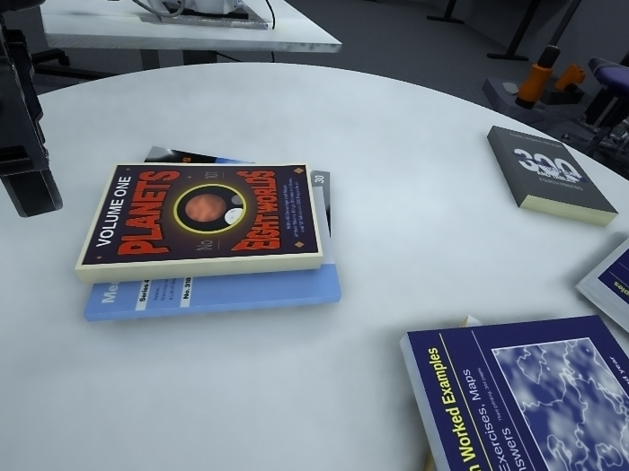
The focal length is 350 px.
### From where this photo was taken, how far away is the dark brown book seen at x=261, y=225? Give it in inches.
Around 13.6 in

### Please determine how far apart point x=219, y=466 and the dark brown book seen at x=261, y=225 are. Give it in inches.
Around 7.4 in

### How far is point x=577, y=350 from where the picture was taken? Give it in inches.
Around 12.3 in

### Please tell me the depth of point x=111, y=173 as seen from the camera. Give it in inches.
Around 14.4 in

